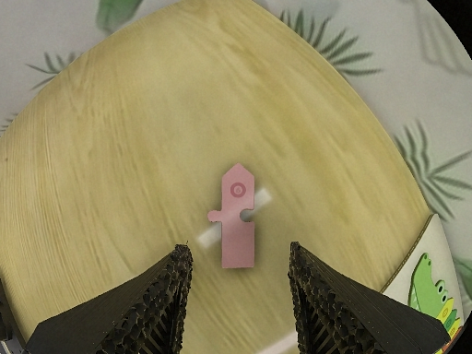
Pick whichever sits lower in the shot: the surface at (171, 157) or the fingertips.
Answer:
the fingertips
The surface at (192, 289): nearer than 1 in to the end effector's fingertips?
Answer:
no
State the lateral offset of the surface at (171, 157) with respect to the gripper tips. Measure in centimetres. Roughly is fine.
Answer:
left: 5
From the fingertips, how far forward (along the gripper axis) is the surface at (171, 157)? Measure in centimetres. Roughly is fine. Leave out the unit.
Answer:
7
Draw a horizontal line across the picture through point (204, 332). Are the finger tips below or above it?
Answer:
above
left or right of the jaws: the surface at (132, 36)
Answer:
left
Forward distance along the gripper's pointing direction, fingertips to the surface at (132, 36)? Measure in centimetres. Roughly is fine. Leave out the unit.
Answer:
17
